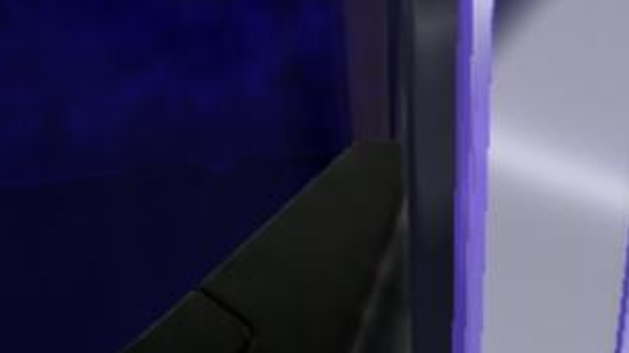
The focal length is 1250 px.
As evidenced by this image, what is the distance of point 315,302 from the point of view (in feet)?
0.237

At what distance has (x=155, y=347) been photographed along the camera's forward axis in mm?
68

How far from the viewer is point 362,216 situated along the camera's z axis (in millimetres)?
86

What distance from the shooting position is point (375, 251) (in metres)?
0.080

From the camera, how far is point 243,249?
0.081 m

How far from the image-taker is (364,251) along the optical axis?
80 mm

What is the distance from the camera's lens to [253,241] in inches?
3.26

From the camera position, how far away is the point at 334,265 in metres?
0.078

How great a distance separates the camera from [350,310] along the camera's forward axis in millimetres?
71
